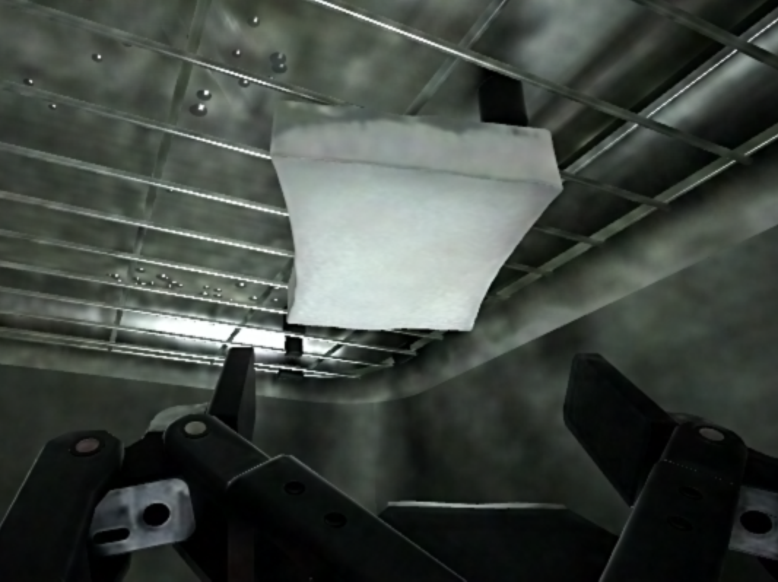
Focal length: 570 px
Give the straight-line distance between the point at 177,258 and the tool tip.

Around 160 mm

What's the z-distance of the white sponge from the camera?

Around 167 mm

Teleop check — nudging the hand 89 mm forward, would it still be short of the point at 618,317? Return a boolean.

False

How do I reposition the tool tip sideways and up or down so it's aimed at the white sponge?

8 mm left and 38 mm up

